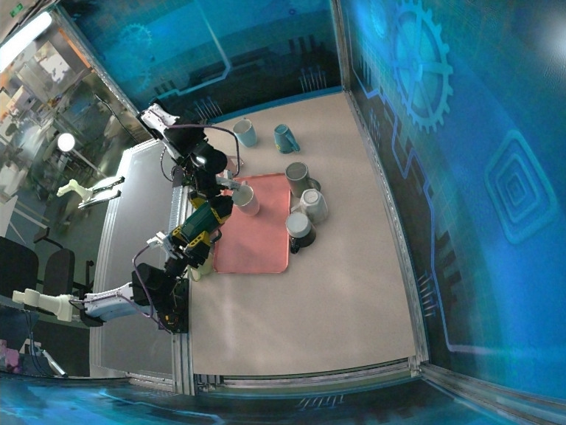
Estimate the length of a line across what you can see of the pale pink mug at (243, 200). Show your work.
Physical size ≈ 7.6 cm
Edges: (235, 207), (254, 193)
Apparent size = √((254 − 235)² + (207 − 193)²) = 24 px
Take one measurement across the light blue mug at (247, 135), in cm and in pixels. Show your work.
Physical size ≈ 12.0 cm
Edges: (238, 121), (254, 145)
Apparent size = √((254 − 238)² + (145 − 121)²) = 29 px
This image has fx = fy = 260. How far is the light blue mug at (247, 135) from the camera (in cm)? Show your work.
Depth = focal length × physical size / apparent size = 260 × 12.0 / 29 = 107.6 cm
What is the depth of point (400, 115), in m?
0.599
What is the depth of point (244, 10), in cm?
78.7
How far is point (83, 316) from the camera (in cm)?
55.8
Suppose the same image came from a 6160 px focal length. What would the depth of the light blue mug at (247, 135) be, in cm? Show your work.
Depth = focal length × physical size / apparent size = 6160 × 12.0 / 29 = 2549.0 cm
